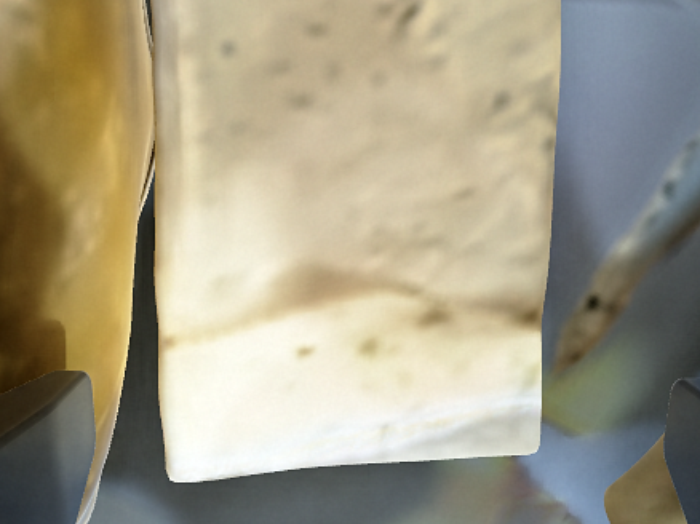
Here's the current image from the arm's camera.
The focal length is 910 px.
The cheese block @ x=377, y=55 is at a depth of 11.3 centimeters.
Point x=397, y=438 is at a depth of 13.0 centimeters.
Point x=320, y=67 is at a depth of 11.3 centimeters.
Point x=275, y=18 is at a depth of 11.1 centimeters.
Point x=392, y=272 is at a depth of 12.2 centimeters.
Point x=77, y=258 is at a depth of 11.0 centimeters.
